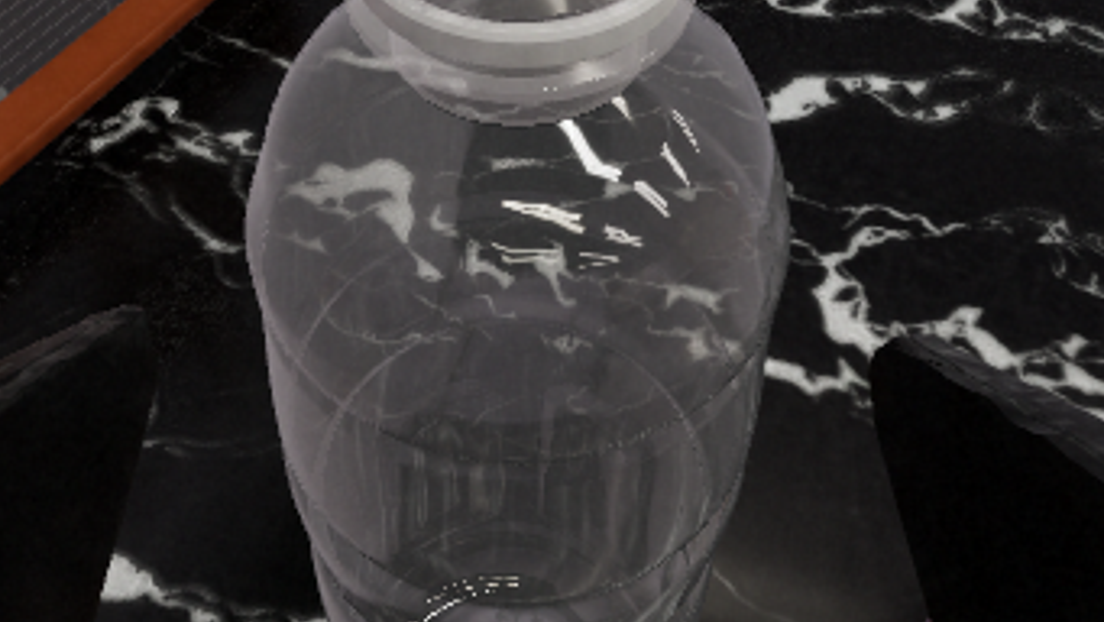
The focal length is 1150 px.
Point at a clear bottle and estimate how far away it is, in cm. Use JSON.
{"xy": [509, 519], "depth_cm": 12.1}
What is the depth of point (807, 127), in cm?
35.6
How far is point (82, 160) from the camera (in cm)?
35.6
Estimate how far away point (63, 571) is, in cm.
11.9
